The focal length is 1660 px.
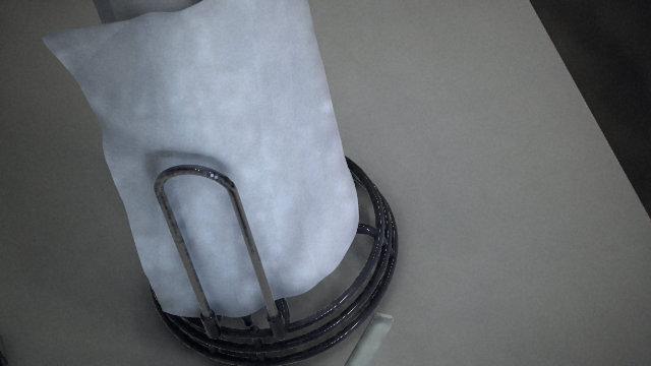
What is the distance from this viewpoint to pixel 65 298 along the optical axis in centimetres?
110.7

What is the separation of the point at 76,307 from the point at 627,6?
1.39 m

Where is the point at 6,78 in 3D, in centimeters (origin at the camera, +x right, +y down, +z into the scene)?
(-23.6, -7.7, 123.4)

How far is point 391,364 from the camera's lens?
1039 millimetres

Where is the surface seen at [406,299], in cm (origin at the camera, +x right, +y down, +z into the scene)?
(5.2, 7.5, 106.6)

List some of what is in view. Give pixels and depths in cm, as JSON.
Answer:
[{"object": "paper towel holder", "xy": [174, 322], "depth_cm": 106.1}]

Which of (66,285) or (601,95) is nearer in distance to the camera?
(66,285)

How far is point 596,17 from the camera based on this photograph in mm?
2312

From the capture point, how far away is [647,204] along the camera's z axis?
2.12 m

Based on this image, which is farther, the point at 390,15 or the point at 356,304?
the point at 390,15

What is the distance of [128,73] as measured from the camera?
84.5cm

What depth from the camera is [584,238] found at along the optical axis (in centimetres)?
107.3

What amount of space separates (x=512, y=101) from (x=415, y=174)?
0.290 feet

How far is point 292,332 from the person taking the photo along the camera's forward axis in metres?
1.06

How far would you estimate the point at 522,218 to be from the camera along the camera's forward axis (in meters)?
1.09

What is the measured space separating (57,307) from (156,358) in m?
0.08

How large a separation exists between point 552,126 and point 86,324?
340 mm

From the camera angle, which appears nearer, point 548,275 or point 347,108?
point 548,275
